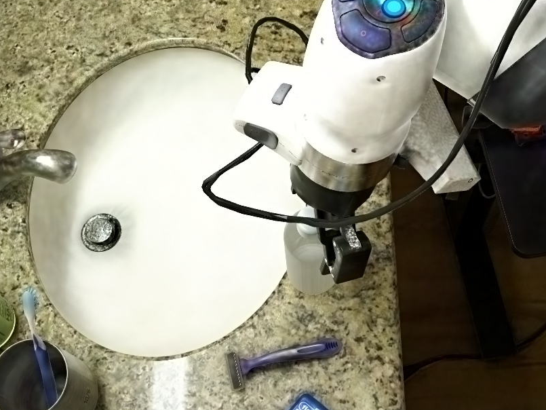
### From the camera's point of view, is the purple razor at (321, 349) or the spot at (401, 113) farther away?
purple razor at (321, 349)

### Is the spot at (355, 119) more distant from the camera than 1 m?
No

### What's the depth of the toothbrush at (47, 379) in this frame, in m?
0.800

### Who is nearer to the camera, the spot at (422, 31) or the spot at (44, 198)?
spot at (422, 31)

